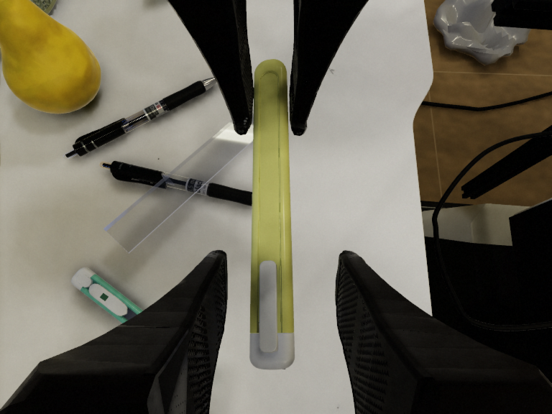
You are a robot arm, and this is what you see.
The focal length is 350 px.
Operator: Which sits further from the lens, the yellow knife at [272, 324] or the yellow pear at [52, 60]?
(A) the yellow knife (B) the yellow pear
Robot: (B)
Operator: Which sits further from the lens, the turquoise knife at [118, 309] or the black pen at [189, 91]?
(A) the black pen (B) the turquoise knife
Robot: (A)
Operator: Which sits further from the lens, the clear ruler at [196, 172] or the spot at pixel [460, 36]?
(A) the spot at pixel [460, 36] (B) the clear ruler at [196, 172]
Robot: (A)
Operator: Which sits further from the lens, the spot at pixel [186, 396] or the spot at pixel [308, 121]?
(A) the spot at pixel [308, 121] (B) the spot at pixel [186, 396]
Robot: (A)
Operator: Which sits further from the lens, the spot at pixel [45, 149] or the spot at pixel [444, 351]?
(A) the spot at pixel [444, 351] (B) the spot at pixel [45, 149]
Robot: (B)
